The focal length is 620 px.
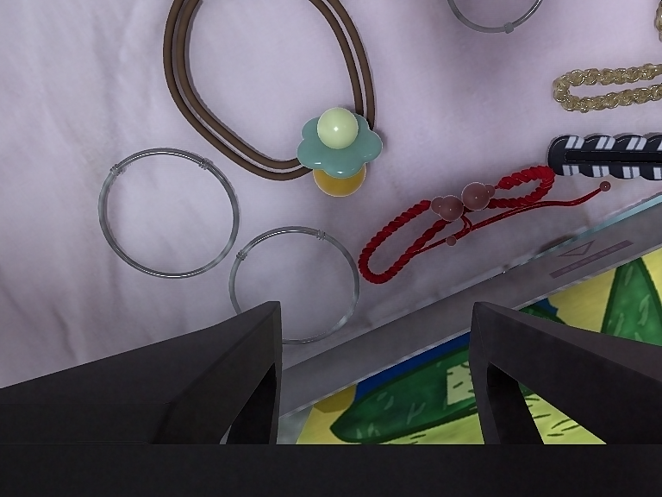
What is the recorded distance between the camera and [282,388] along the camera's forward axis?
214 mm

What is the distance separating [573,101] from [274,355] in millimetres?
134

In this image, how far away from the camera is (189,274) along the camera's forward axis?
213 millimetres

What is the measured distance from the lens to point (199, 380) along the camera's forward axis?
2.42 inches

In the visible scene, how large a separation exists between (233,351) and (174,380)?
0.055ft

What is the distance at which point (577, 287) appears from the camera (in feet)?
0.697

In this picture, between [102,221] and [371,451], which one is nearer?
[371,451]

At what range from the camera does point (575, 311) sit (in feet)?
0.710

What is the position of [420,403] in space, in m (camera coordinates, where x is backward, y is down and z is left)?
(-0.227, 0.057, -0.033)

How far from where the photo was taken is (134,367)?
2.61 inches

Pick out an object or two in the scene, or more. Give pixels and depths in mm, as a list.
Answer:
- silver bangle (139, 154): 195 mm
- flower hair tie (337, 142): 175 mm
- black white hair clip (594, 149): 196 mm
- gray tray box (558, 268): 193 mm
- gold chain (628, 99): 192 mm
- red cord bracelet (450, 204): 200 mm

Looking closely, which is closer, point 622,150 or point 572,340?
point 572,340

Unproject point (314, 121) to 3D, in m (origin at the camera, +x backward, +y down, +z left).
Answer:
(-0.186, -0.038, 0.005)

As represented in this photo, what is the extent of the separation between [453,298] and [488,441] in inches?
3.99

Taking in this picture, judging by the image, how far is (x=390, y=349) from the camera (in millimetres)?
198

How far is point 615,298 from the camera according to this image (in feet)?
0.706

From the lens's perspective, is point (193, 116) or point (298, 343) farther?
point (298, 343)
